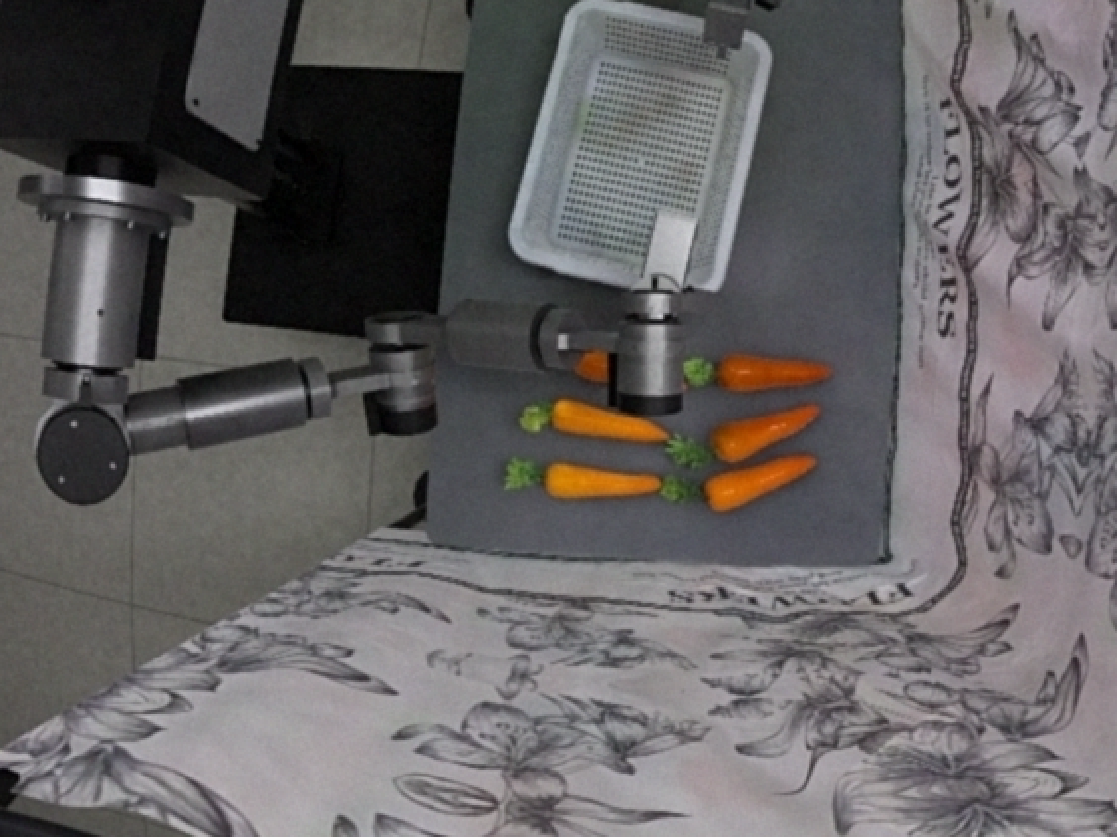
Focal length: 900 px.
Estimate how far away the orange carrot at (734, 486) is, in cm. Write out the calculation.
Physical size: about 16.3 cm
Edge pixels: (666, 497), (795, 477)
Size in the image = sqrt((795 - 666)^2 + (497 - 477)^2) = 131 px
Distance from the camera = focal length * physical size / size in the image = 900 * 16.3 / 131 = 112.0 cm
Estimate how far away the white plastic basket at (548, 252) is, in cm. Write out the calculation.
Physical size: about 34.1 cm
Edge pixels: (610, 283), (670, 12)
Size in the image = sqrt((670 - 610)^2 + (283 - 12)^2) = 278 px
Distance from the camera = focal length * physical size / size in the image = 900 * 34.1 / 278 = 110.4 cm
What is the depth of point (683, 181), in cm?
115.1
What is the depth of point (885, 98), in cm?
117.0
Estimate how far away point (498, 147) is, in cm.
114.7
